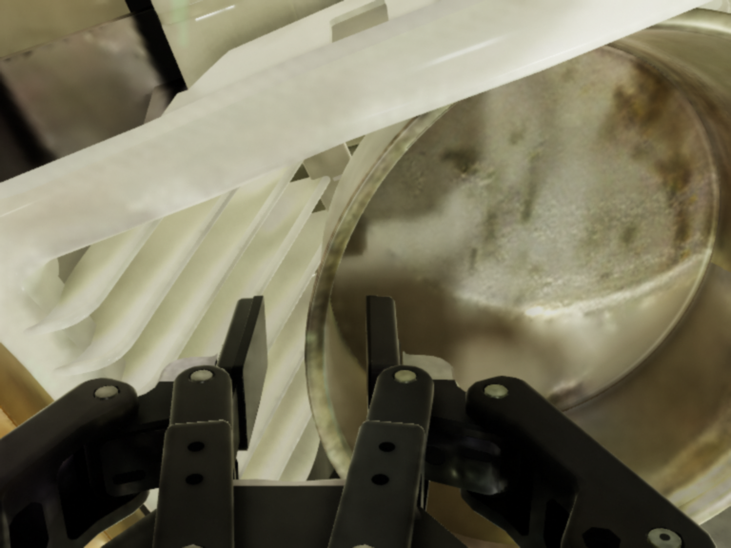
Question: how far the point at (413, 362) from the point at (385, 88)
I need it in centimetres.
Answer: 6.1 centimeters

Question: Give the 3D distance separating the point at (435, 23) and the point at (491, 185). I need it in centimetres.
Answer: 10.1 centimeters

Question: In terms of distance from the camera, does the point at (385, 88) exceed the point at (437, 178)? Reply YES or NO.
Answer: NO

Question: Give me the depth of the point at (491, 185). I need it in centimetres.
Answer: 26.2 centimeters

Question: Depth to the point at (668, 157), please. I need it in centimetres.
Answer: 27.1 centimeters

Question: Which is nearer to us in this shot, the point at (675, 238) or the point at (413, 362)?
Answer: the point at (413, 362)

